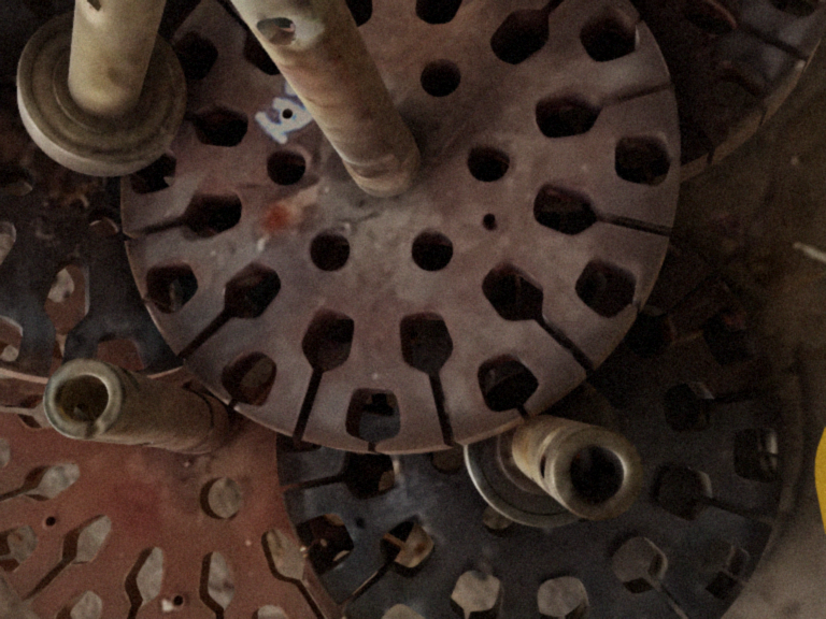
How far should you strafe to line up with the surface at [700, 392]? Roughly is fine. -> right 3 in
From this vantage point, how far off is the purple brown bare stator @ [384, 188]? Roughly is fine. -> 9 in
Which way to the surface at [330, 407] from the tool tip, left or right? -> left
What distance along the pointing axis separates the jaws from the surface at [259, 595]? Roughly is fine. -> 3 in
With a tolerance of 0.93 in, is the gripper pointed at the purple brown bare stator @ [384, 188]? -> no
What forward distance along the tool axis separates the fingertips from the surface at [700, 392]? Roughly is fine. -> 5 in
What's the approach distance from the fingertips to the surface at [330, 407]? Roughly is fine. -> 3 in
Is the tool tip left of the surface at [259, 595]? -> no
